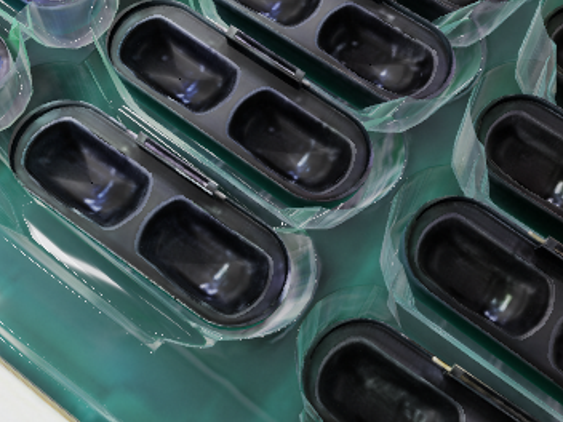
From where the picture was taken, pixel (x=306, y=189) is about one hundred thirty-seven millimetres away.
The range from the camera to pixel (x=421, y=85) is one hundred fifty millimetres.
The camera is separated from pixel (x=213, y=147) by one hundred forty-two millimetres.
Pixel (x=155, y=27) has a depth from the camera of one hundred forty-nine millimetres.
